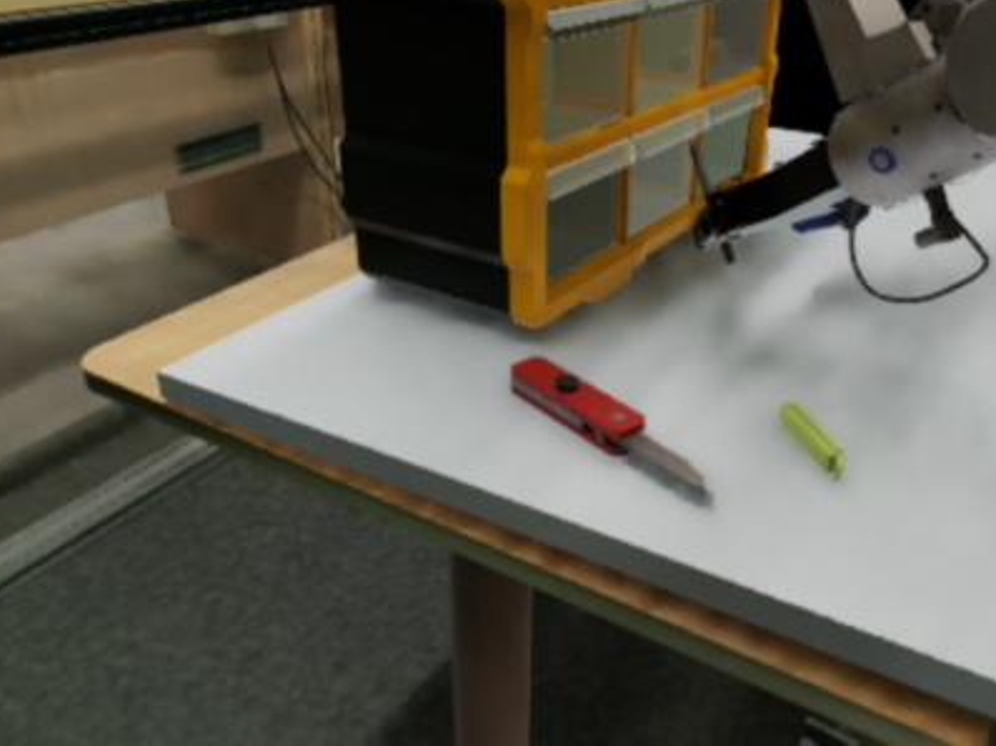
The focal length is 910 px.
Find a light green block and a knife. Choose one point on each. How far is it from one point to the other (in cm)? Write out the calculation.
Light green block: pixel (819, 444), depth ≈ 47.1 cm
Knife: pixel (614, 439), depth ≈ 47.3 cm
Difference in the image plane ≈ 10.6 cm
Depth difference = 47.3 − 47.1 = 0.2 cm
Total distance = √(difference in the image plane² + depth difference²) = √(10.6² + 0.2²) = 10.6 cm
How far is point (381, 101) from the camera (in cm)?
58.4
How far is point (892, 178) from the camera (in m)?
0.44
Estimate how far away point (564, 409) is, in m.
0.50
